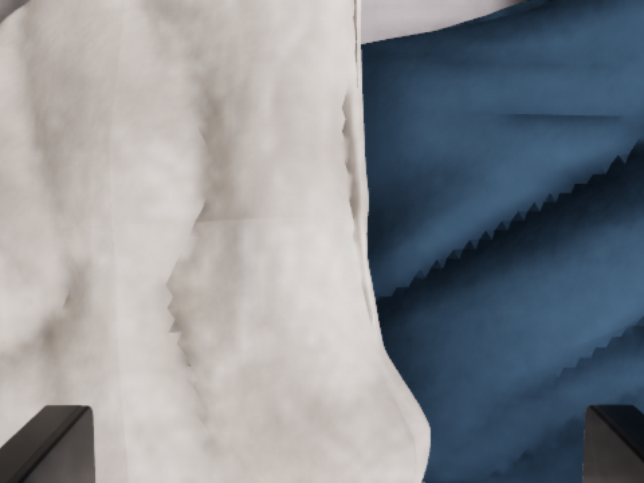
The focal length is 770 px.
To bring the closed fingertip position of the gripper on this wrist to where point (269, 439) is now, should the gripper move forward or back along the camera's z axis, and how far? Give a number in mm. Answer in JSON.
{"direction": "forward", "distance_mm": 23}

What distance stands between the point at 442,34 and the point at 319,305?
0.287ft

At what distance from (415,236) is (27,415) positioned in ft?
0.305

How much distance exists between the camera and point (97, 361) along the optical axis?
14.8 cm

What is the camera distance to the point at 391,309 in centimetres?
18.6

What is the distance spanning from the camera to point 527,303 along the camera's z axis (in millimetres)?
177

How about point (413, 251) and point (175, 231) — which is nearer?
point (175, 231)

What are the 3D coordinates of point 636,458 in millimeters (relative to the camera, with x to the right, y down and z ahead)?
(39, 27, 96)

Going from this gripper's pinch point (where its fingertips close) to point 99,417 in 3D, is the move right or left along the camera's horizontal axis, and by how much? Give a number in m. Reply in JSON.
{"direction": "left", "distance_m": 0.046}

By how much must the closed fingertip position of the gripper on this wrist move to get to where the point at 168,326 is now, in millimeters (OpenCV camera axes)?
(-33, -17, 28)

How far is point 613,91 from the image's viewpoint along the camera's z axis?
0.187 meters

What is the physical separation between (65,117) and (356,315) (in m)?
0.070

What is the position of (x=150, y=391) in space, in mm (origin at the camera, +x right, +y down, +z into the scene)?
(-33, 29, 150)

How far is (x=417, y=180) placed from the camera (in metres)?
0.187

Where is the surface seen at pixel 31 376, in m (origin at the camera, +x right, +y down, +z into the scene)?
(-0.059, 0.027, 0.155)

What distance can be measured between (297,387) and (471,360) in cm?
5.4

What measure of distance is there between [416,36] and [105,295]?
0.101 m

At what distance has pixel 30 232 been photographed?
15.5cm

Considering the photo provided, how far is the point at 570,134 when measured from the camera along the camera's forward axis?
185 millimetres

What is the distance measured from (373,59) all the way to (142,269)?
0.262 ft

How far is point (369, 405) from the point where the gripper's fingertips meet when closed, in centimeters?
2.1

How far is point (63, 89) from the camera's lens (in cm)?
15.5

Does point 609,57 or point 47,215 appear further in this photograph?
point 609,57

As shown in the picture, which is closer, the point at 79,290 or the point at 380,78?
the point at 79,290

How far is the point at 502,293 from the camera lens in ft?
0.582
